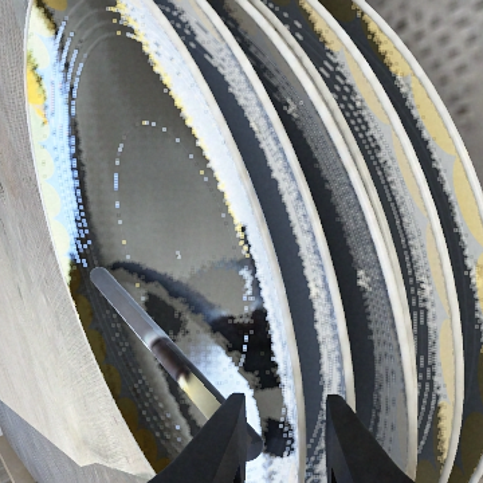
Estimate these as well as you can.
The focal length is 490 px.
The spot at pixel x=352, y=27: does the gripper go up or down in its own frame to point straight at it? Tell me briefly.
The gripper should go up.
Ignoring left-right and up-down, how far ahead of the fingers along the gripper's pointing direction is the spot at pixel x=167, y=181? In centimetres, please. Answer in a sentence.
The approach-axis offset between the TCP and the spot at pixel x=167, y=181 is 8.8 centimetres.
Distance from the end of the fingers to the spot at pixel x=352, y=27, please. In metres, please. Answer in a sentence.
The distance separating the spot at pixel x=352, y=27 from the fingertips is 0.094 metres.
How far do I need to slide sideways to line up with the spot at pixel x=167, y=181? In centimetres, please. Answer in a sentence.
The arm's lateral step to align the jaws with the spot at pixel x=167, y=181 is 4.5 centimetres to the left.
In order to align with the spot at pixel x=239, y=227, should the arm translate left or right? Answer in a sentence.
To line up with the spot at pixel x=239, y=227, the gripper must shift left.
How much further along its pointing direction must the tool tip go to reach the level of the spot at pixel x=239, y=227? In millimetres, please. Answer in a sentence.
The along-axis distance from the fingertips to the spot at pixel x=239, y=227 works out to 44 millimetres.
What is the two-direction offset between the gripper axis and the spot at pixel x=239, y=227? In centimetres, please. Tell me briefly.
Shift 1.4 centimetres to the left and 2.7 centimetres up.
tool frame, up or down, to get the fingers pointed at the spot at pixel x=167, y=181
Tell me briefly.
It's up in the gripper's frame.
